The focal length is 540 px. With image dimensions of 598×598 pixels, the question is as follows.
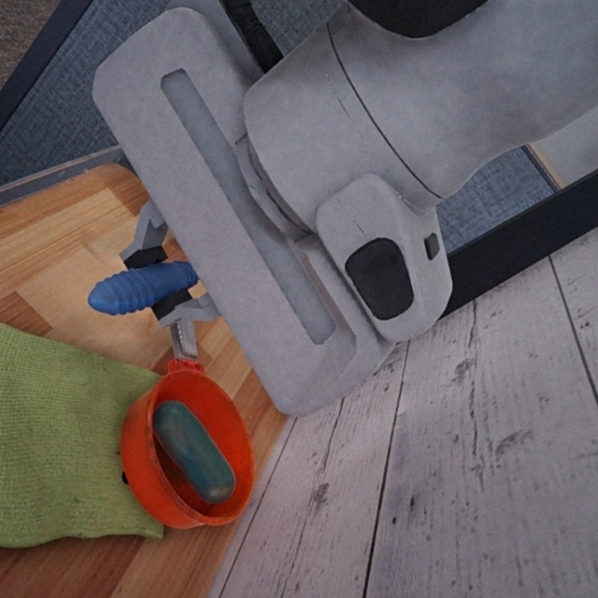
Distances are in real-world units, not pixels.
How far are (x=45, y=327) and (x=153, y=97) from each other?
149 mm

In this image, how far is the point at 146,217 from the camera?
0.28m

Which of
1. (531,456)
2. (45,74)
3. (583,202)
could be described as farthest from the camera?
(45,74)

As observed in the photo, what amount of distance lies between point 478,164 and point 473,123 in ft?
0.09

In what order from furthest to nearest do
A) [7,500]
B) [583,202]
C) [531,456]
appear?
[583,202], [7,500], [531,456]

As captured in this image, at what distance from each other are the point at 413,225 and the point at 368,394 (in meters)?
0.17

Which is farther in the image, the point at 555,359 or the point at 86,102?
the point at 86,102

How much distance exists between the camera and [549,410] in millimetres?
219

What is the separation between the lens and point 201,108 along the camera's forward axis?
0.25 meters

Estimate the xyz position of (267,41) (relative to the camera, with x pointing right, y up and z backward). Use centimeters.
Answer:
(-1.4, 11.4, -23.7)

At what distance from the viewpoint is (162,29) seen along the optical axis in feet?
0.79

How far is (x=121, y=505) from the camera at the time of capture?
10.86 inches

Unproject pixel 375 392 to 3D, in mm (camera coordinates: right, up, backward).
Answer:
(50, -61, -350)

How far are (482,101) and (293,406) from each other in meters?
0.16

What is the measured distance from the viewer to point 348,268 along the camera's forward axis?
0.21 meters

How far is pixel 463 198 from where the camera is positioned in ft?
1.42

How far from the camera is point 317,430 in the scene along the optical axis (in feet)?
1.21

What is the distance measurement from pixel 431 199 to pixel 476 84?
4.9 centimetres

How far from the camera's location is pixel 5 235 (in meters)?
0.33

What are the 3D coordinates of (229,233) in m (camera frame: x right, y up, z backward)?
(-0.033, 0.031, -0.253)

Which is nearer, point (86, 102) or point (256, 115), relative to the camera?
point (256, 115)

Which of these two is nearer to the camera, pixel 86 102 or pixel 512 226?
pixel 512 226
